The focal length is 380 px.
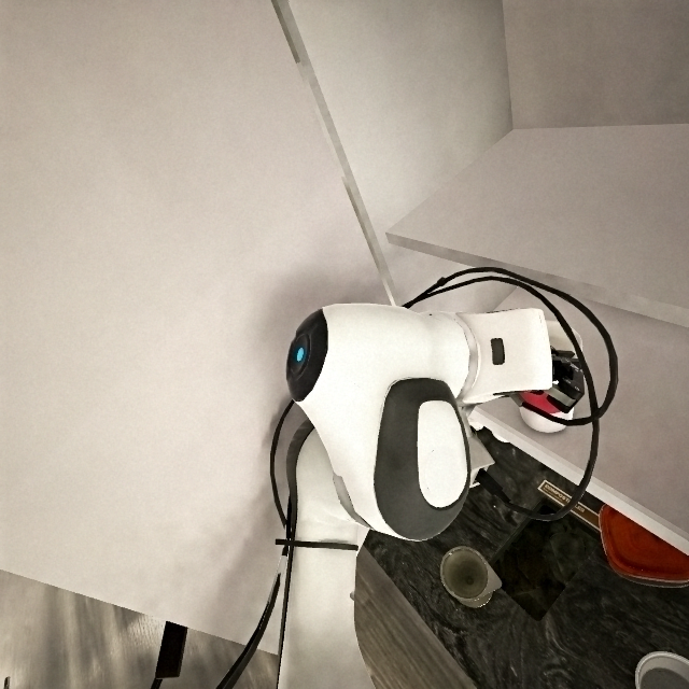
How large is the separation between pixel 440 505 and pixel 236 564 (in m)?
0.27

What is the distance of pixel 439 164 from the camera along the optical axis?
53.5 centimetres

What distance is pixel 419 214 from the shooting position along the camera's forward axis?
1.712 feet

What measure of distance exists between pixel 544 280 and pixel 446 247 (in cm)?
12.0

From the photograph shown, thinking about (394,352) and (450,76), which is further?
(450,76)

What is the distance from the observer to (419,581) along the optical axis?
95.4 cm

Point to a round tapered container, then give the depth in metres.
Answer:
[470,575], 0.909 metres

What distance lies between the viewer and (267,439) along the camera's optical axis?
0.42 metres

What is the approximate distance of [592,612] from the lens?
0.80 meters

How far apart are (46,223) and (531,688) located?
1.07m

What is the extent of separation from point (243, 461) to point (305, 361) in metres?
0.18

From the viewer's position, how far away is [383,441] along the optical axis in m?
0.26

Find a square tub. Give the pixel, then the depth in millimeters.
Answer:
(624, 574), 780 millimeters

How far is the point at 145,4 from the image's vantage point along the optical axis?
26.7 cm

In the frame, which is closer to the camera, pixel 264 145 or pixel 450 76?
pixel 264 145

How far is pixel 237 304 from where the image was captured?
0.36m

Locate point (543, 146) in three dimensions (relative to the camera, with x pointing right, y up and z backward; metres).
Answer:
(0.271, 0.269, -0.522)

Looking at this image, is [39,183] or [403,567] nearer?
[39,183]

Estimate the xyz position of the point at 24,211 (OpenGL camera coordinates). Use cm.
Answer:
(-19.3, 8.0, -23.1)
